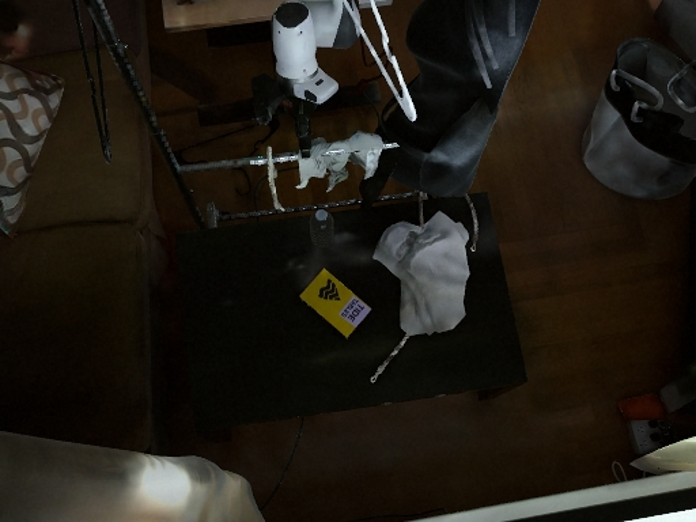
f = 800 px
Question: Range to the black plastic hanger at (103, 144)? In metres, please. A rough figure will do.
Answer: I'd say 1.2 metres.

Question: Range to the spot at (339, 466)? In metres, please. A rough figure will do.
Answer: I'd say 2.5 metres.

Question: Range to the grey-green patterned cloth at (310, 169)? In metres, please. A rough figure will do.
Answer: I'd say 1.9 metres.

